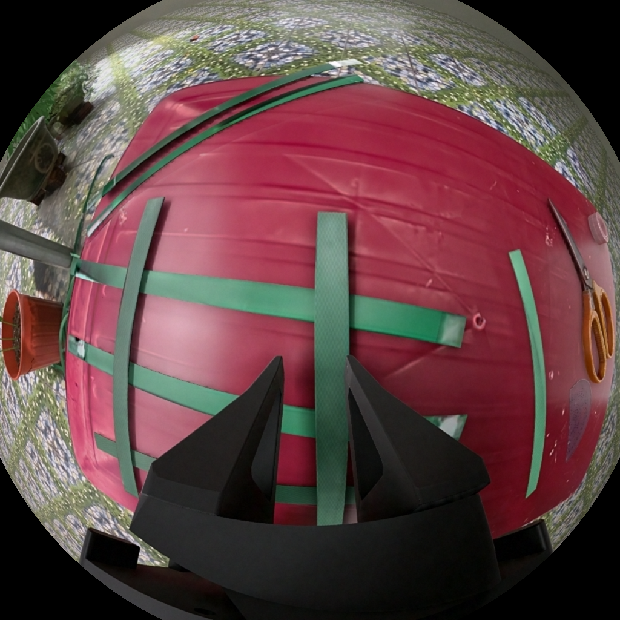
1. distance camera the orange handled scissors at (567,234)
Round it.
~0.12 meters
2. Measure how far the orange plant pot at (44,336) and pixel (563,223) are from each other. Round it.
~1.31 meters
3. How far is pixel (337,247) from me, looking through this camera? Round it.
~0.12 meters
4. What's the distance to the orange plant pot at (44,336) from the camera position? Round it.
~0.48 meters
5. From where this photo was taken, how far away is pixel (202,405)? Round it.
~0.12 meters
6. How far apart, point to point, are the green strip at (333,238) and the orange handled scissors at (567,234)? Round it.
~0.24 meters
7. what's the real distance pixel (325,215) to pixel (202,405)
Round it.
~0.13 meters
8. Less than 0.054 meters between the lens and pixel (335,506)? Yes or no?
no
